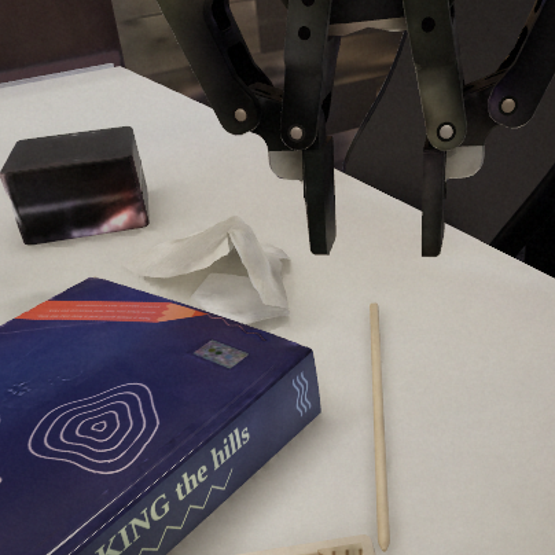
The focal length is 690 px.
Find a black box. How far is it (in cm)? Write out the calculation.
Pixel: (106, 183)
Edge pixels: (7, 195), (144, 174)
Span in the image = sqrt((144 - 7)**2 + (195 - 174)**2) = 139 px
Actual span ~ 12.5 cm
Depth = focal length * actual span / span in the image = 690 * 12.5 / 139 = 62.1 cm
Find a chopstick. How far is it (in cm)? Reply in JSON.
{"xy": [382, 526], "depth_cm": 31.0}
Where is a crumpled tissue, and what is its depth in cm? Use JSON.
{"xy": [214, 291], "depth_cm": 52.6}
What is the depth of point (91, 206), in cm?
63.1
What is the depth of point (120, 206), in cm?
63.6
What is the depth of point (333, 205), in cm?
25.2
